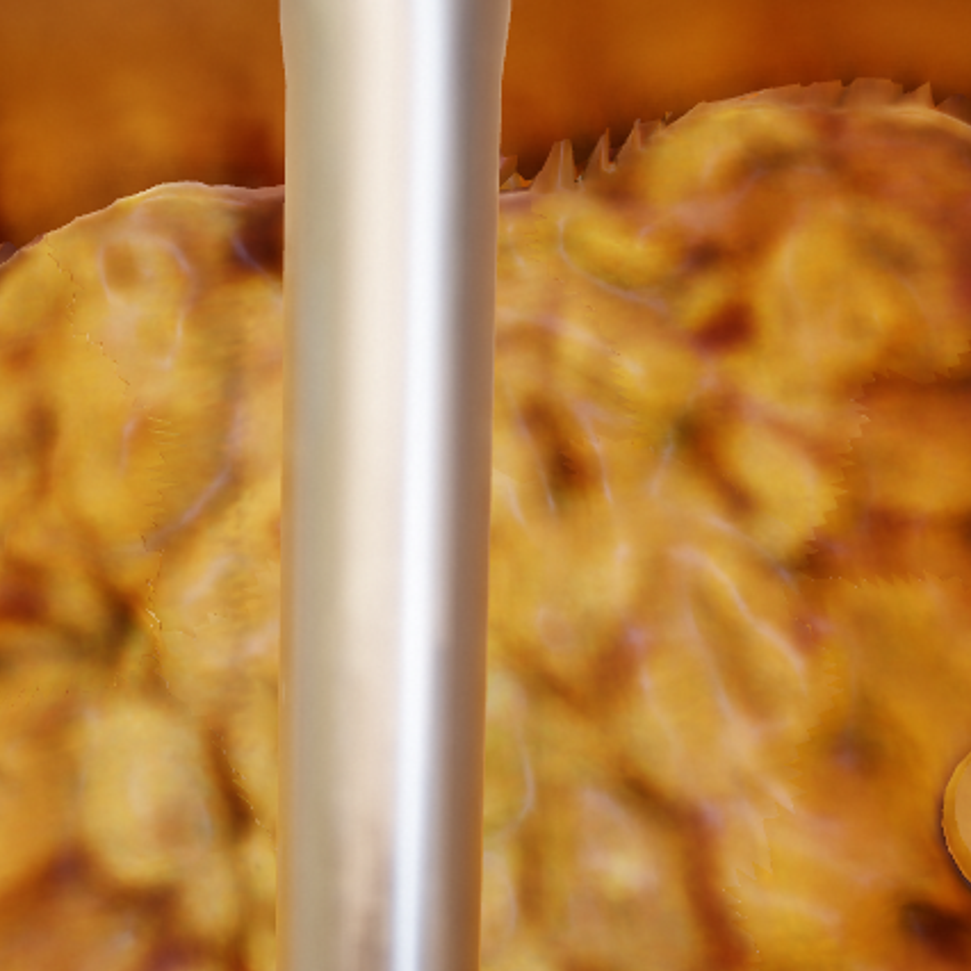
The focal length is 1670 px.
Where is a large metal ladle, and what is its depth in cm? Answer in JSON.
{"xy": [422, 169], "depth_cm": 13.2}
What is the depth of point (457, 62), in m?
0.134
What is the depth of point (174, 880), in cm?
21.8
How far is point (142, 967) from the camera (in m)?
0.214
